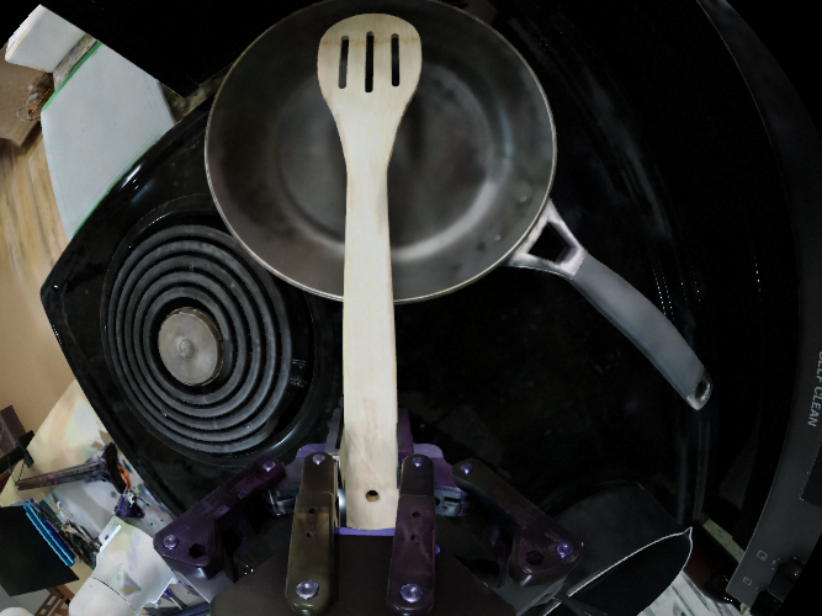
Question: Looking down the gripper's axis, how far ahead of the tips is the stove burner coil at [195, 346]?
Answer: 7.1 centimetres.

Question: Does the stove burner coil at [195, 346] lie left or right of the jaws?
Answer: Left.

